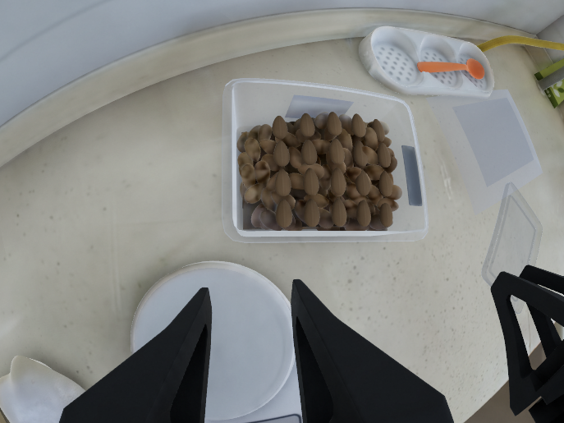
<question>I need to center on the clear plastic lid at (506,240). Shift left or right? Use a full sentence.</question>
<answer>For alignment with the clear plastic lid at (506,240), the direction of travel is right.</answer>
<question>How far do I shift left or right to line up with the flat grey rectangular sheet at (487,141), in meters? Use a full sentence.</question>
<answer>The side-to-side move that centers the gripper on the flat grey rectangular sheet at (487,141) is 0.342 m to the right.</answer>
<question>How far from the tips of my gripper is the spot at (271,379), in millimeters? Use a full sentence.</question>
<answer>Right now, the spot at (271,379) is 145 mm from the gripper tips.</answer>
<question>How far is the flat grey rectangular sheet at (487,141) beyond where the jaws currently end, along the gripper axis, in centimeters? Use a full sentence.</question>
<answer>Only counting the approach direction, the flat grey rectangular sheet at (487,141) is forward of the fingertip plane by 24.2 cm.</answer>
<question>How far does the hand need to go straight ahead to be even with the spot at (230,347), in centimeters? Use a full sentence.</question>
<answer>The fingertips would draw level with the spot at (230,347) after a forward move of 5.2 cm.</answer>
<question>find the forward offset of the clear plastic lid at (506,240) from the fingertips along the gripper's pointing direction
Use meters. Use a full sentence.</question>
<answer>Measured along the approach axis, the fingertips are short of the clear plastic lid at (506,240) by 0.166 m.</answer>
